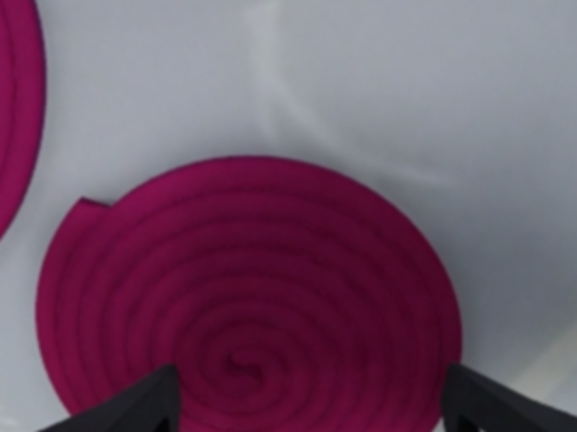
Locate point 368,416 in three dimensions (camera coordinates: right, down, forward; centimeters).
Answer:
(2.5, 6.0, 14.4)

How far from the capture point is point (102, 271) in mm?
129

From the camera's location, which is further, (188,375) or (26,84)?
(188,375)

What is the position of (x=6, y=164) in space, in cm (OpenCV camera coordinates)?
(-7.4, -1.6, 12.0)

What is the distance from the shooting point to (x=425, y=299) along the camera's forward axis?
132 mm

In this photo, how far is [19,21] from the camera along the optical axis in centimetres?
10.9

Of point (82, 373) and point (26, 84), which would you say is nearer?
point (26, 84)

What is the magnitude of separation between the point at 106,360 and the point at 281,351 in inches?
2.05

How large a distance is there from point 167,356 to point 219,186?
2.06 inches

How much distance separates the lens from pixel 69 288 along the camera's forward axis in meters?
0.131

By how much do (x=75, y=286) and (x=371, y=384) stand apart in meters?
0.089

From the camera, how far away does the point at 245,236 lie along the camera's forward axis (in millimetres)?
126

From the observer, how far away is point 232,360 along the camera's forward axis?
0.141 meters

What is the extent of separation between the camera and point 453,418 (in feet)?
0.379

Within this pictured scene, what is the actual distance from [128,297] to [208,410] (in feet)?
0.142

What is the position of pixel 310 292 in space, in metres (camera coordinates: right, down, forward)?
(0.006, 0.020, 0.131)

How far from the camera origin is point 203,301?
0.433ft

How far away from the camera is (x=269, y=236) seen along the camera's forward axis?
127mm

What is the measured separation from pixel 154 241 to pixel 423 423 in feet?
0.322
